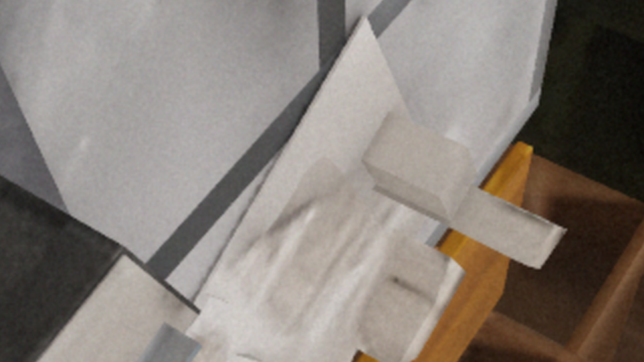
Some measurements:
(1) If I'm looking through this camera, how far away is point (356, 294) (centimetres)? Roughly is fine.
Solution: 147
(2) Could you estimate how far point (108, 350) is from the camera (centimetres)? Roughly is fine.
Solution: 58
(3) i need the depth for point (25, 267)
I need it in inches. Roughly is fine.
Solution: 22
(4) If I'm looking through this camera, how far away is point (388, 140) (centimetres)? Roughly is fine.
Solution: 131
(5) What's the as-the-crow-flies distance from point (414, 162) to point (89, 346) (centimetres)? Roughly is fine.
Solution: 77
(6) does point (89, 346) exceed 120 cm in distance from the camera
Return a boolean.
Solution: False
